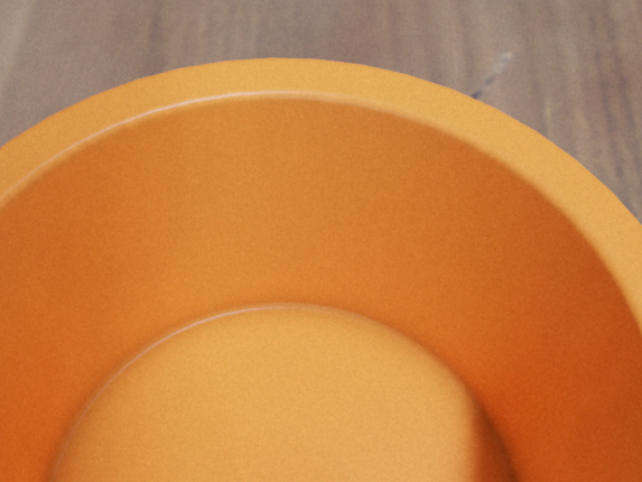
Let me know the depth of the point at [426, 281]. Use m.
0.091 meters
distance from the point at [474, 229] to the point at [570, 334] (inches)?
0.5 inches
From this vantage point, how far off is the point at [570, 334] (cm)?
7.7 centimeters
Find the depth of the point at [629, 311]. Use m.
0.068 meters
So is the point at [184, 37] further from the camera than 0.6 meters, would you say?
no
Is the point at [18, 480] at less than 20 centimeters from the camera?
yes
